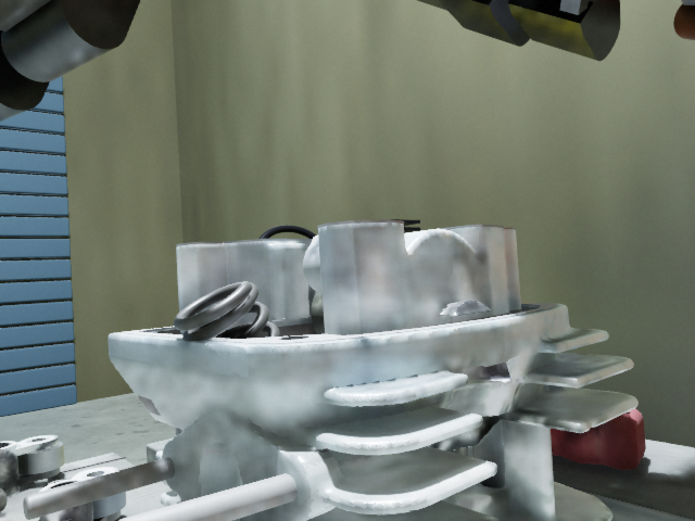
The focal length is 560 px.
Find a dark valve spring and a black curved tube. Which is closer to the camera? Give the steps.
Dark valve spring: pixel (238, 307), depth ≈ 13.9 cm
Black curved tube: pixel (273, 232), depth ≈ 133.1 cm
Depths: 13.9 < 133.1
Closer: dark valve spring
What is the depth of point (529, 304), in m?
0.201
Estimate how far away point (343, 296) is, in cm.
13.7
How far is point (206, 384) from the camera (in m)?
0.135
